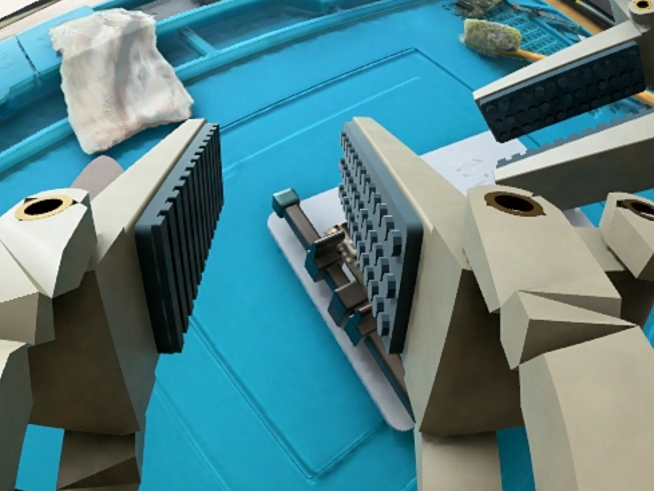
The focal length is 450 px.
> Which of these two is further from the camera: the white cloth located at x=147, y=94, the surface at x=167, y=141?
The white cloth located at x=147, y=94 sits farther back.
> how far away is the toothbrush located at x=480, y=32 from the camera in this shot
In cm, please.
I'd estimate 22.3 cm.
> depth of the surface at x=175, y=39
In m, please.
That's 0.203 m.
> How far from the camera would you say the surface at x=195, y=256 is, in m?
About 0.069 m from the camera.
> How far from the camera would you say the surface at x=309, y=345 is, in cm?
The camera is 12.9 cm from the surface at x=309, y=345.
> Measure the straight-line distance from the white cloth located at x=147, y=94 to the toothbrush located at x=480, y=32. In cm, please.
Close to 17.7 cm.
